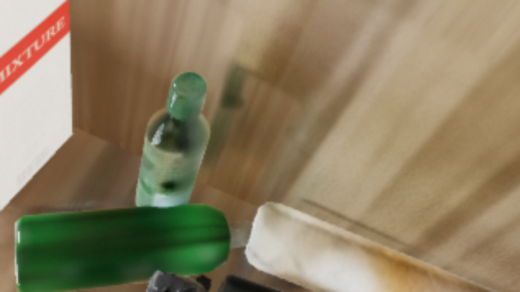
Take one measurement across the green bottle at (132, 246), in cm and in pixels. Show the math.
Real size ≈ 13.5 cm
Endpoints: (14, 257), (250, 237)
Size in the image = √((250 - 14)² + (257 - 237)²) = 237 px
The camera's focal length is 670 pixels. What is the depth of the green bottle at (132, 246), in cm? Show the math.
Depth = focal length × real size / size in the image = 670 × 13.5 / 237 = 38.2 cm
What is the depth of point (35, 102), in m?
0.367
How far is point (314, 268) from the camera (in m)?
0.412
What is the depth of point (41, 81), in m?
0.360
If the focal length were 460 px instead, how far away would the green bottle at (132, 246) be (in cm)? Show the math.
Depth = focal length × real size / size in the image = 460 × 13.5 / 237 = 26.2 cm
